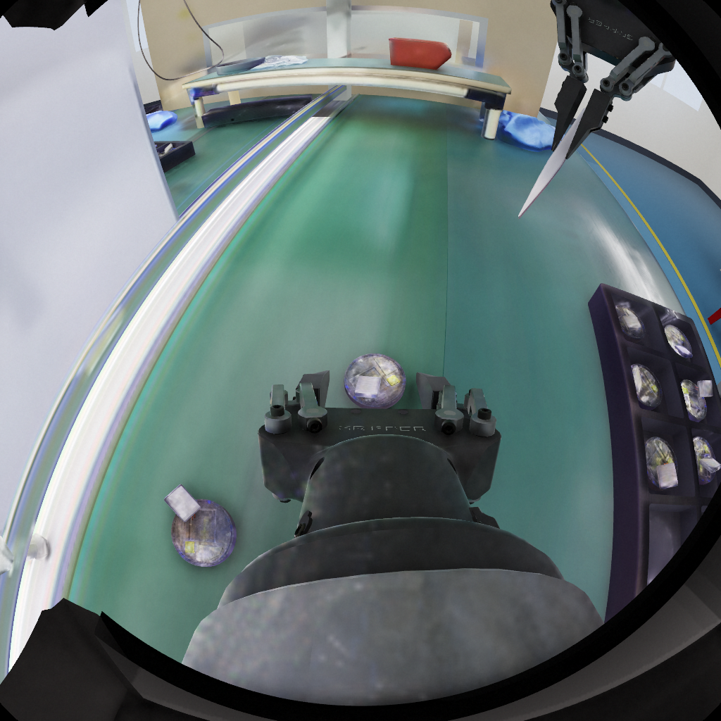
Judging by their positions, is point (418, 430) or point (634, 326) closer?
point (418, 430)

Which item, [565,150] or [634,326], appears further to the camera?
[634,326]

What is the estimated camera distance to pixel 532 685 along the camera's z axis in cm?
0.9

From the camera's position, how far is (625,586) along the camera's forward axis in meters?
0.135

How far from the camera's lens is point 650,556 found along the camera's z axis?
5.83 inches

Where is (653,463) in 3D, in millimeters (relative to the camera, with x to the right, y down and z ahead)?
(219, 77, 181)

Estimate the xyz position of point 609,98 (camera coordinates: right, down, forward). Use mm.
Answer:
(162, -171, 134)

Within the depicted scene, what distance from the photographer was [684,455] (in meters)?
0.177

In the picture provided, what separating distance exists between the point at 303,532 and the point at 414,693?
52 millimetres

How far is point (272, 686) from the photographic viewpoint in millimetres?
20

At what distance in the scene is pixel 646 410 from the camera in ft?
0.631

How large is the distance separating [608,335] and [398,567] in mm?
299

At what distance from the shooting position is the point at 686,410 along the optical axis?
0.191m

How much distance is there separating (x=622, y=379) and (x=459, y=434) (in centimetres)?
18.9

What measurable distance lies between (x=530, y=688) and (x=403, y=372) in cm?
22.7

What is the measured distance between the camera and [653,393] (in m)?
0.212

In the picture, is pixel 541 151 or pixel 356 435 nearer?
pixel 356 435
